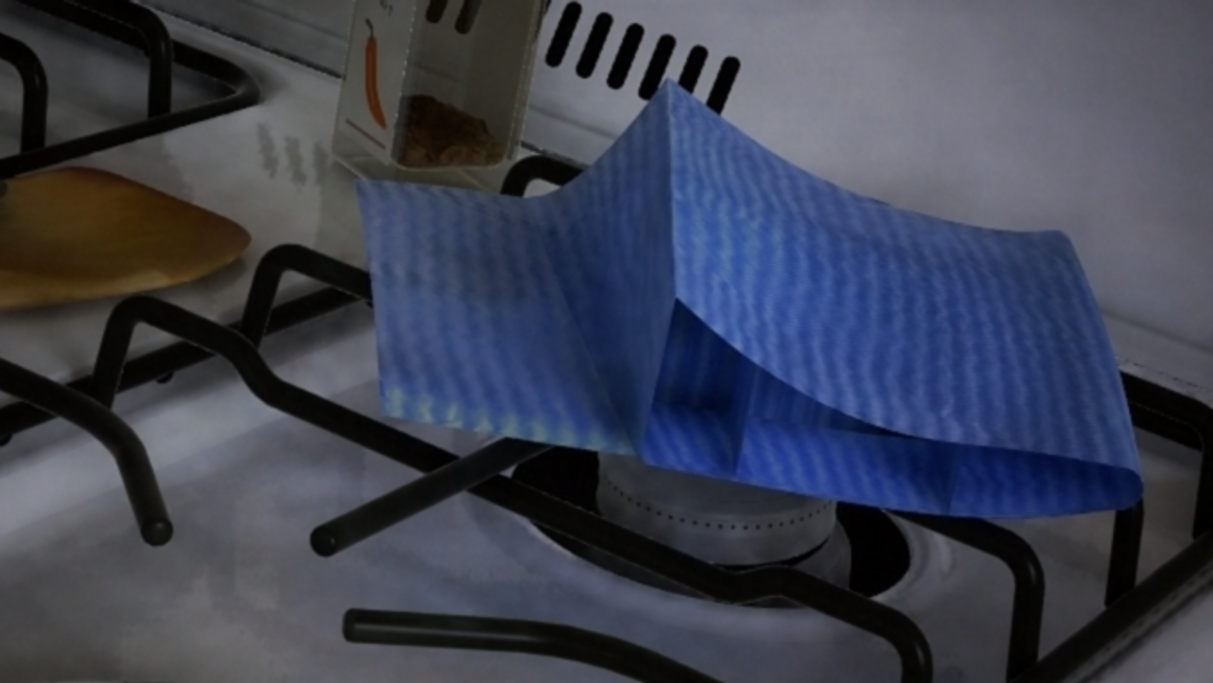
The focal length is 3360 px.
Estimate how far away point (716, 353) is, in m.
0.759
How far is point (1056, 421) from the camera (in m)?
0.736
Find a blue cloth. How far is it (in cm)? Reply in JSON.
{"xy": [717, 348], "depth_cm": 75.8}
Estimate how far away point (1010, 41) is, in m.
0.938
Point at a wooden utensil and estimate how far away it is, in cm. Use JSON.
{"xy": [4, 241], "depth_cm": 84.6}
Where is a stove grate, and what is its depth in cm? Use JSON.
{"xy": [202, 336], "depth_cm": 76.0}
